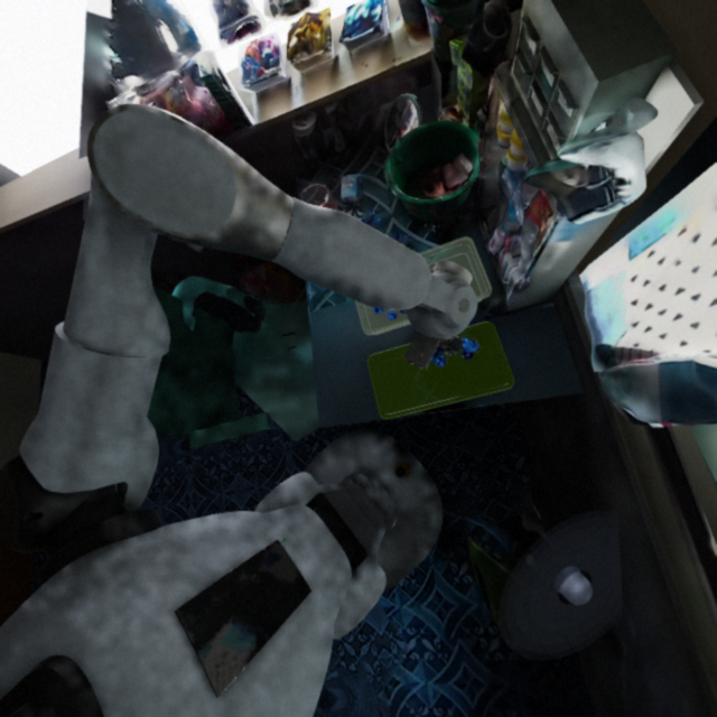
1. Of the spot at <309, 669> and the spot at <14, 658>, which sits deeper in the scene?
The spot at <309, 669>
2. Of the spot at <580, 124> and the spot at <248, 709>, which sits deeper in the scene?
The spot at <580, 124>
3. Of the spot at <707, 114> and the spot at <199, 659>, which sits deeper in the scene?
The spot at <707, 114>
4. Length of the straight line joining the spot at <14, 658> and the spot at <580, 124>?
72.3 cm
